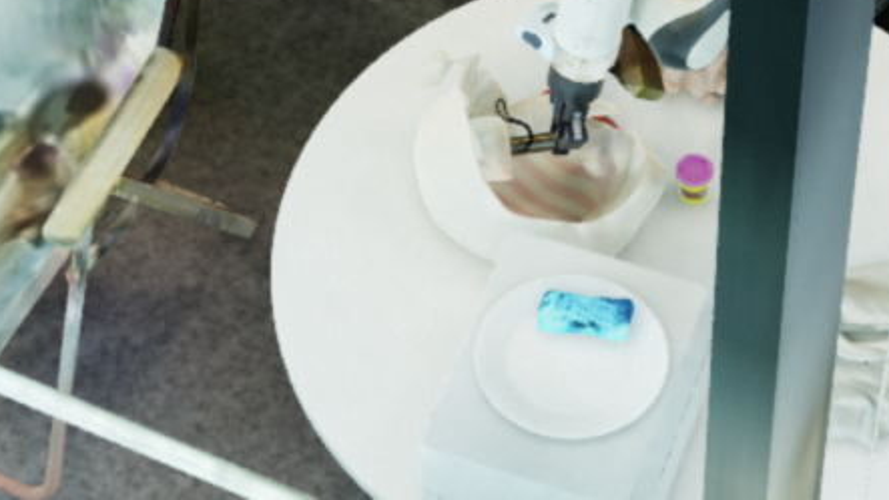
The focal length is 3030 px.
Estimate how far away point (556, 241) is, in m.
3.814
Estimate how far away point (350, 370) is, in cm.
390.0
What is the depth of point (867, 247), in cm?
397.7
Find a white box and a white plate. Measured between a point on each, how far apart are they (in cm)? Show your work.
White box: at (498, 464), depth ≈ 361.1 cm
White plate: at (566, 380), depth ≈ 367.8 cm
Difference across the image ≈ 12.6 cm
Depth difference = 367.8 - 361.1 = 6.7 cm
Straight-line distance = √(difference across the image² + depth difference²) = √(12.6² + 6.7²) = 14.3 cm
